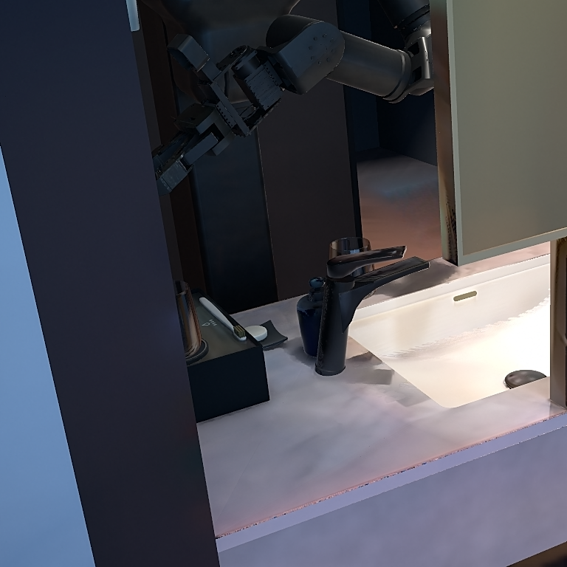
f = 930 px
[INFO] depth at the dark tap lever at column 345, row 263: 1.29 metres
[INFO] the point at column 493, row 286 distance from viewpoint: 1.67 metres
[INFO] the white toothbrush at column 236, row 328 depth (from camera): 1.31 metres
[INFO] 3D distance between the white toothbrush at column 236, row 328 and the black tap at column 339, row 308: 0.15 metres
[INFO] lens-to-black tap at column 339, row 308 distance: 1.32 metres
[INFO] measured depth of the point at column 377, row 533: 1.12 metres
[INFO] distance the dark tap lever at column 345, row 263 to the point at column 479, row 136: 0.33 metres
